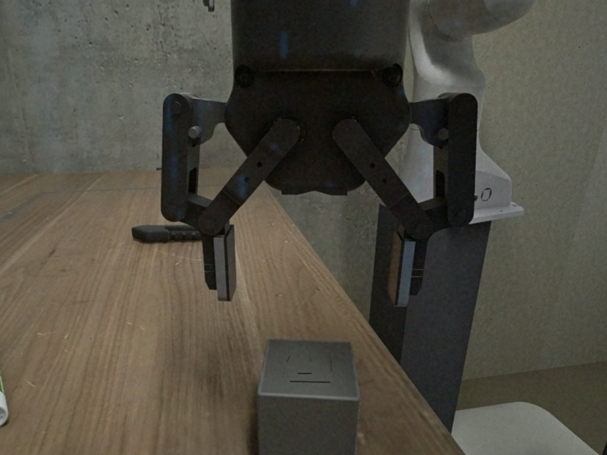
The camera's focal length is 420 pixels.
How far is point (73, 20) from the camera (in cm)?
97.9
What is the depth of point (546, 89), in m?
1.262
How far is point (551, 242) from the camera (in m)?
1.476
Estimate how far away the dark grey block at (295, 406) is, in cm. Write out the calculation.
Physical span ~ 5.3 cm
Edge pixels: (257, 405), (359, 410)
Span in pixels = sqrt((359 - 257)**2 + (410 - 405)**2) = 102 px
Depth = focal length * physical span / span in pixels = 420 * 5.3 / 102 = 21.8 cm
